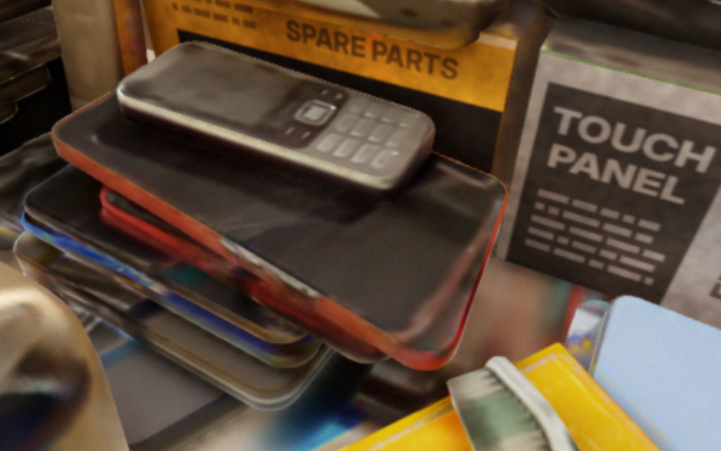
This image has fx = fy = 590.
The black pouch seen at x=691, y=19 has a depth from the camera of 7.8 inches.
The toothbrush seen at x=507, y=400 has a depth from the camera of 6.0 inches.
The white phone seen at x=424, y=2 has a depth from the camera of 7.4 inches.
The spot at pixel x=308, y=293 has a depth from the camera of 6.6 inches.
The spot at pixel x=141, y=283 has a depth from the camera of 7.8 inches.
